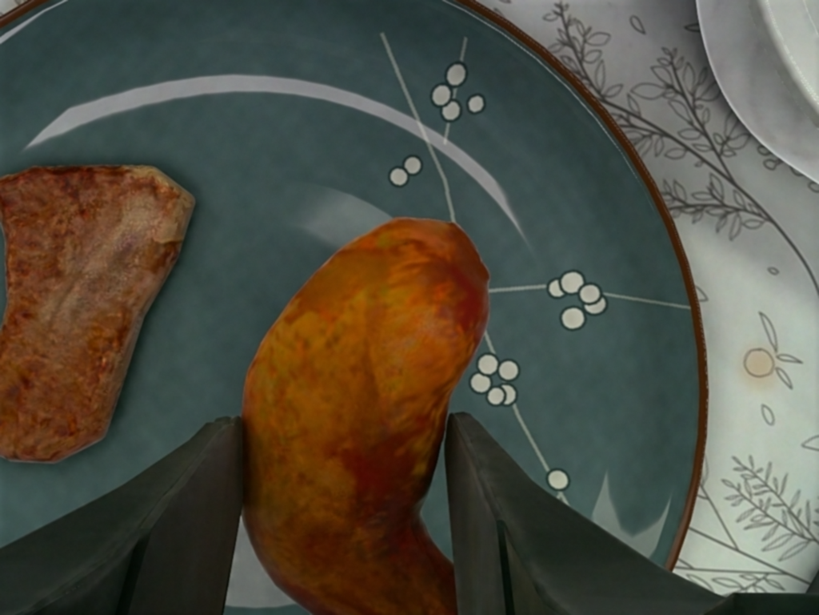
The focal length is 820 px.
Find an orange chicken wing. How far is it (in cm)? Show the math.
Pixel: (361, 474)
Opposite edges: (242, 403), (445, 424)
Apparent size = √((445 - 242)² + (424 - 403)²) = 204 px
Real size ≈ 3.6 cm
Depth = focal length × real size / apparent size = 820 × 3.6 / 204 = 14.5 cm
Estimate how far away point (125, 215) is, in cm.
19.9
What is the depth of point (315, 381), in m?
0.134
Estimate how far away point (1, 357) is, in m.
0.193
